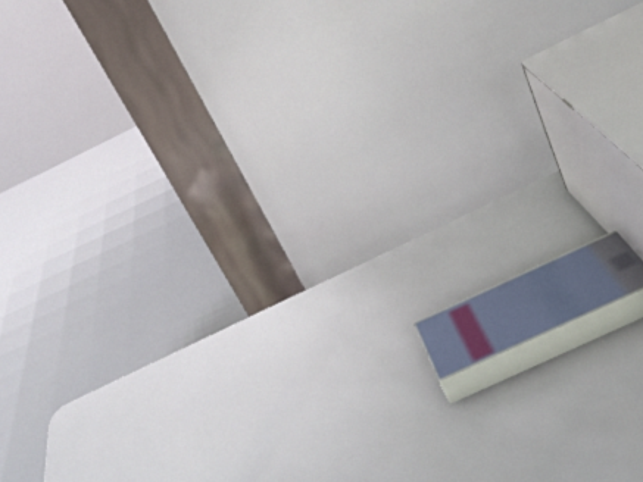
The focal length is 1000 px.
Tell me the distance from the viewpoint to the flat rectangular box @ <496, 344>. Roughly 0.671 metres.
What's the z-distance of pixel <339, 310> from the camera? Roughly 0.810 metres.
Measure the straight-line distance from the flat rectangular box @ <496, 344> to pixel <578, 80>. Roughly 0.191 metres.
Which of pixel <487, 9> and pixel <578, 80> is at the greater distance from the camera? Pixel <487, 9>.
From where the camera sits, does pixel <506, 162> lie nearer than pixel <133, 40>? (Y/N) N.
